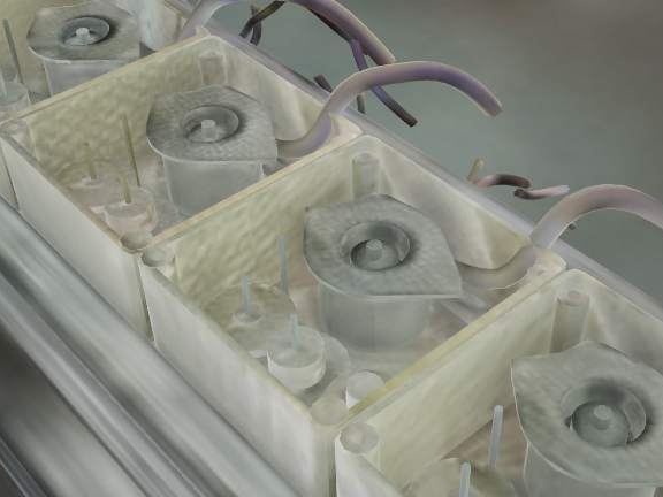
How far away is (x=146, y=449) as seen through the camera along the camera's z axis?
180mm

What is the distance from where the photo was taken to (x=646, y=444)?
0.485 feet

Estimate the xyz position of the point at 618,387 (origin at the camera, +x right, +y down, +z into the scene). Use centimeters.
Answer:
(4.4, 2.1, 15.6)

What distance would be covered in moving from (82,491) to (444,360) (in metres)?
0.061

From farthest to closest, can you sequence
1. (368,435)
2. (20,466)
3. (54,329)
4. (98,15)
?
1. (98,15)
2. (54,329)
3. (20,466)
4. (368,435)

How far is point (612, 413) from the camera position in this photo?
0.155 metres

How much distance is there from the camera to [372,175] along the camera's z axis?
19.5 cm

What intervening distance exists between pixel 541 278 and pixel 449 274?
1.7 centimetres

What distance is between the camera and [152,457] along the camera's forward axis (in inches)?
7.04

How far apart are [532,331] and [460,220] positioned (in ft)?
0.089

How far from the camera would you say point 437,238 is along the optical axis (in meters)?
0.182

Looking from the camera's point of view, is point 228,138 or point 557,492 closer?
point 557,492

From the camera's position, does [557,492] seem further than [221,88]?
No

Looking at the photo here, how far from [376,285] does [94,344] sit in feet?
0.173

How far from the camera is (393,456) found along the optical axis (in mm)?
156

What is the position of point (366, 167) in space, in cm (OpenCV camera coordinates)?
(0.7, -1.5, 19.4)

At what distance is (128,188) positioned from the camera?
0.193 m

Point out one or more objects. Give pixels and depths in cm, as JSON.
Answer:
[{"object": "translucent housing", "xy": [184, 115], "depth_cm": 21.3}]
